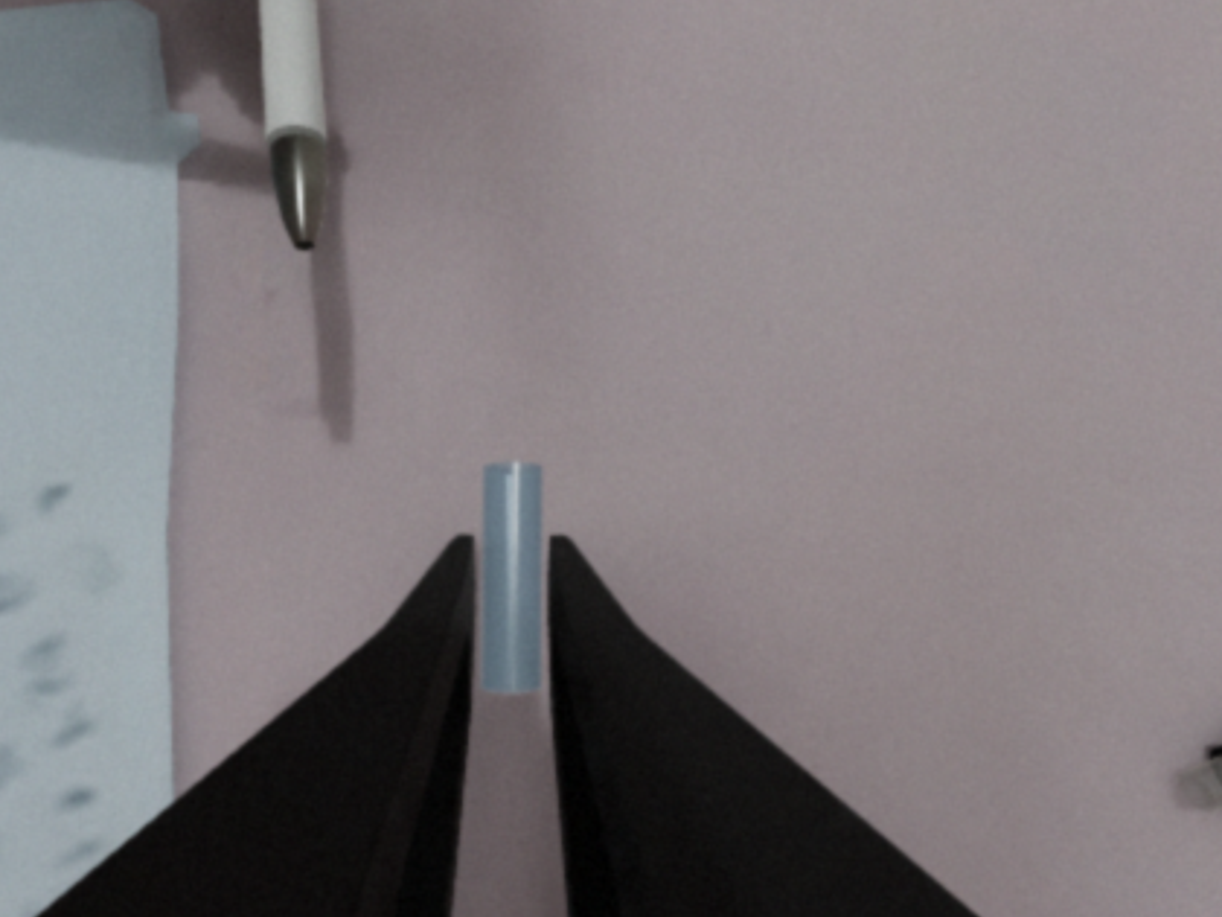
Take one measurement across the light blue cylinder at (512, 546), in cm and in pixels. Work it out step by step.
Physical size: about 3.3 cm
Edges: (512, 460), (512, 692)
Apparent size = 692 - 460 = 232 px
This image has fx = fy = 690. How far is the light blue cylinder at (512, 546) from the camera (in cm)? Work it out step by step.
Depth = focal length * physical size / apparent size = 690 * 3.3 / 232 = 9.8 cm
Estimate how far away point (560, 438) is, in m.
0.166
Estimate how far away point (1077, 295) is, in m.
0.190
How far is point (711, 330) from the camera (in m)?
0.178
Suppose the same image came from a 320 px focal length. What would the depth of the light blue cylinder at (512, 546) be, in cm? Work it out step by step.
Depth = focal length * physical size / apparent size = 320 * 3.3 / 232 = 4.6 cm
